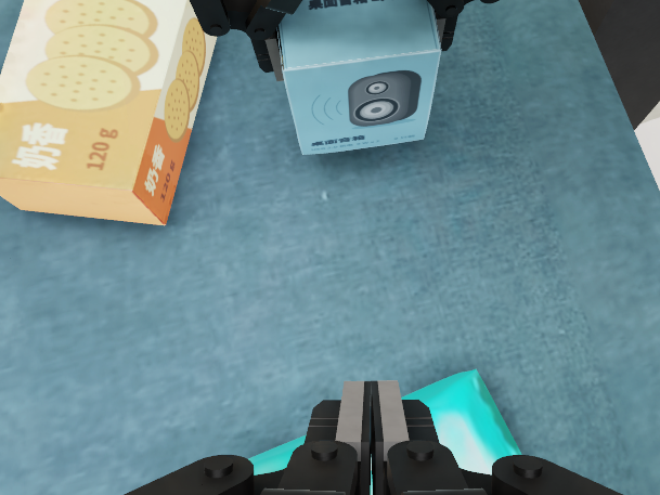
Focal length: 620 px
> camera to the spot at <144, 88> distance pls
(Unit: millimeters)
approximately 325 millimeters
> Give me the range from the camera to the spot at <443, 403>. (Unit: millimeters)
approximately 297 millimeters
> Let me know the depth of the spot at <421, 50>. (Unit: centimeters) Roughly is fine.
approximately 27 centimeters
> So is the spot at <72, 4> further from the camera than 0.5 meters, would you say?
no
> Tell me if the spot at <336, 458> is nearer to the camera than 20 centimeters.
yes
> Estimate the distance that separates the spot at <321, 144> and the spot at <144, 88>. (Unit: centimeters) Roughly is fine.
approximately 10 centimeters
